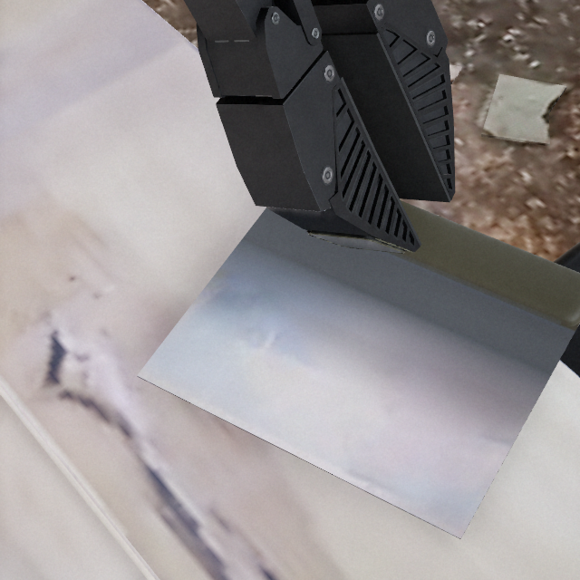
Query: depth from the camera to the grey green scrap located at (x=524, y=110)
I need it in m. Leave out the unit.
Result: 1.453
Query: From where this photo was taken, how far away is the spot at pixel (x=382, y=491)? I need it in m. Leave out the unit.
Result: 0.339
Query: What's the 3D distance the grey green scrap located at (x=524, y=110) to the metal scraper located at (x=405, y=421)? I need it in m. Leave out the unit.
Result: 1.156
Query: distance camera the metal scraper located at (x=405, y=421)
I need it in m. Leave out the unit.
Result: 0.352
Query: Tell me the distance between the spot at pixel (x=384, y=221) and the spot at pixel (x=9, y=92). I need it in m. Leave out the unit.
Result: 0.178
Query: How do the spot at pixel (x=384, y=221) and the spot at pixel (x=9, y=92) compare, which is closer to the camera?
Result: spot at pixel (x=384, y=221)
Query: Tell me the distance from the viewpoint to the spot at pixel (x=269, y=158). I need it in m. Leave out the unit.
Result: 0.335
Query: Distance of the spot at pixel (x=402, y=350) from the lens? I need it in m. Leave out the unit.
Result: 0.366
